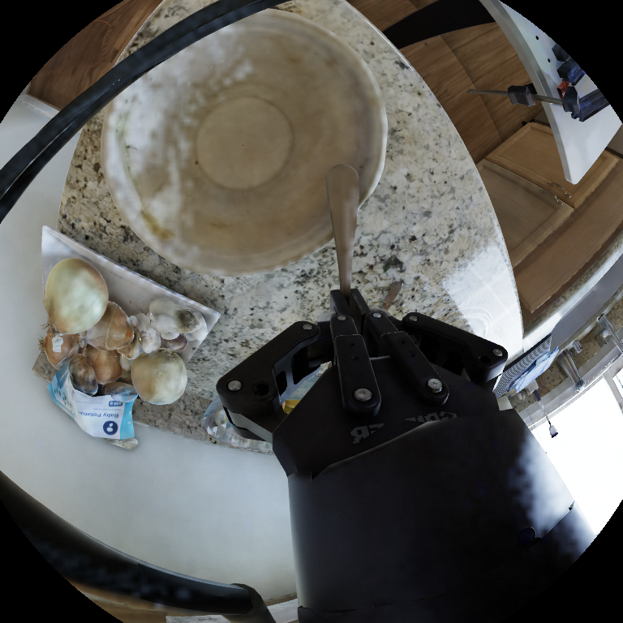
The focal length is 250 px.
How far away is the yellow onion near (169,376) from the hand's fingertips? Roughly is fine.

~27cm

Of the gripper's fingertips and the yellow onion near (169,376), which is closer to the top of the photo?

the gripper's fingertips

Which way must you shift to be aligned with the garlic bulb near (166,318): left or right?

left

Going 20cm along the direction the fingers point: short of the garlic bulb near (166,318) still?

no

